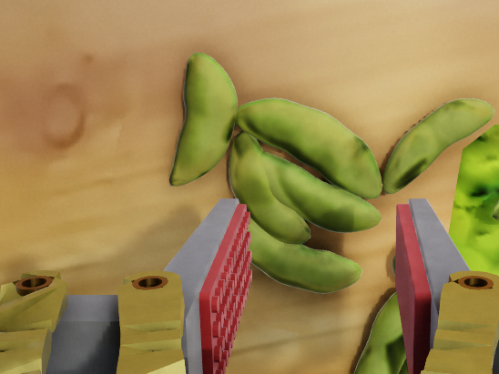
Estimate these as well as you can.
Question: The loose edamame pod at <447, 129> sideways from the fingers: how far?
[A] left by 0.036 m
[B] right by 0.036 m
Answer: B

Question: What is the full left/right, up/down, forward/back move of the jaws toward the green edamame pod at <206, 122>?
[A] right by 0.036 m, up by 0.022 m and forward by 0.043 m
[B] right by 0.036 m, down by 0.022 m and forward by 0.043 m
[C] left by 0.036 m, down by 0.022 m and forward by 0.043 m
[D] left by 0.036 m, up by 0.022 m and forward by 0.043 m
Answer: D

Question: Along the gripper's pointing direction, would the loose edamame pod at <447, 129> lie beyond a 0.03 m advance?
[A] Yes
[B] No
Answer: A

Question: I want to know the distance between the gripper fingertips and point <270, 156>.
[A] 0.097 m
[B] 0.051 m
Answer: B

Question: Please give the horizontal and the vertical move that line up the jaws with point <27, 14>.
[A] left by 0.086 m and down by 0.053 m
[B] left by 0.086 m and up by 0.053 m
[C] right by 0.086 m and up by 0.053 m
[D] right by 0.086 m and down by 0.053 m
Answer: B

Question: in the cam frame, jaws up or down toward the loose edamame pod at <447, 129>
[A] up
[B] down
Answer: A

